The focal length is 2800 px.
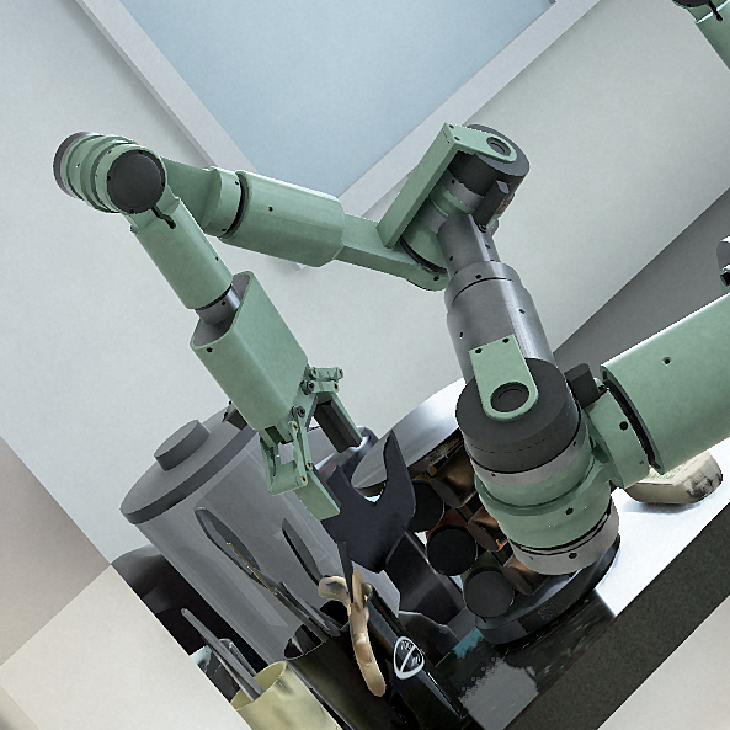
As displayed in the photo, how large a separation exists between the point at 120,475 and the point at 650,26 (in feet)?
3.392

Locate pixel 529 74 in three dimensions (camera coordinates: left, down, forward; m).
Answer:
(-0.237, -0.417, 4.021)

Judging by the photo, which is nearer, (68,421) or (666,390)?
(666,390)

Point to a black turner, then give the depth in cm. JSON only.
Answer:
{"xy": [372, 542], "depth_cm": 247.7}

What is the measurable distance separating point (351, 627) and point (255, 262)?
1431mm

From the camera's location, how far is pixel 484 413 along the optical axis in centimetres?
201.0

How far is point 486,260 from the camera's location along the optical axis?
2300 mm

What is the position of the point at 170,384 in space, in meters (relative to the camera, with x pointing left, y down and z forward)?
(0.265, 0.027, 3.816)

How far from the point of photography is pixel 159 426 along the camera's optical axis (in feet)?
12.495

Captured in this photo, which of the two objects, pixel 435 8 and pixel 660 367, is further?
pixel 435 8

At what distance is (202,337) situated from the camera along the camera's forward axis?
7.423 ft

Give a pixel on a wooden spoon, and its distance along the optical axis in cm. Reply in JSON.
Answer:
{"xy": [366, 654], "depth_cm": 248.3}

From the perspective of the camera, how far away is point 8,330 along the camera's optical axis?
373.8 centimetres

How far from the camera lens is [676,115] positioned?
4.102m

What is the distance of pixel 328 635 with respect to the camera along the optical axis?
102.40 inches

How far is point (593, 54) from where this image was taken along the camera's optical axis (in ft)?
13.313

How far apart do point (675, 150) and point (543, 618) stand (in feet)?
5.366

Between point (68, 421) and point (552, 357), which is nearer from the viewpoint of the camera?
point (552, 357)

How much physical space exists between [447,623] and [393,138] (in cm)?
94.5
